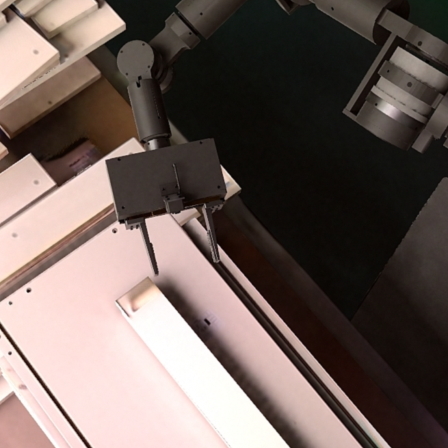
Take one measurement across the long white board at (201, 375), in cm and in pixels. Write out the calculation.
Real size ≈ 6.2 cm
Opposite edges: (185, 389), (218, 362)
Size in the image = √((218 - 185)² + (389 - 362)²) = 43 px
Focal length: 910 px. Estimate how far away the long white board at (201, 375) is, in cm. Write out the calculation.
Depth = focal length · real size / size in the image = 910 · 6.2 / 43 = 131.2 cm
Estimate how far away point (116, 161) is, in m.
1.26
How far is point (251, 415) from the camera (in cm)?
128.9
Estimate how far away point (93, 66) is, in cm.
173.6
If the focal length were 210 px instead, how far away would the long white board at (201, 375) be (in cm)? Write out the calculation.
Depth = focal length · real size / size in the image = 210 · 6.2 / 43 = 30.3 cm
